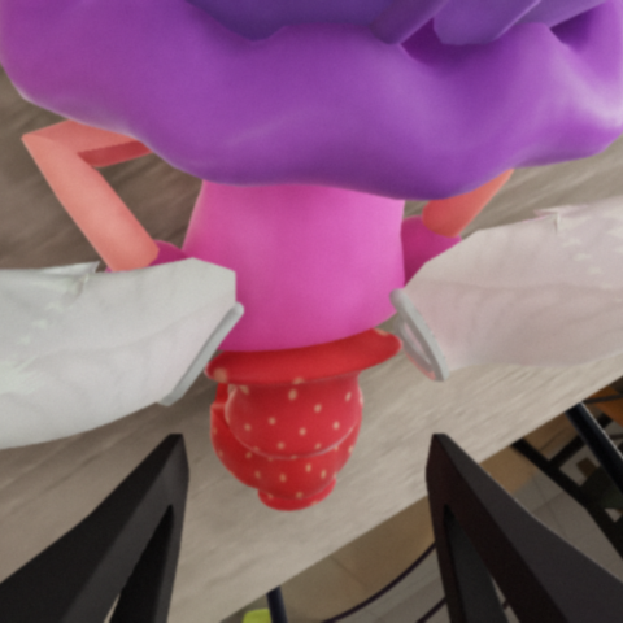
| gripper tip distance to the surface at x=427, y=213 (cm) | 6.0 |
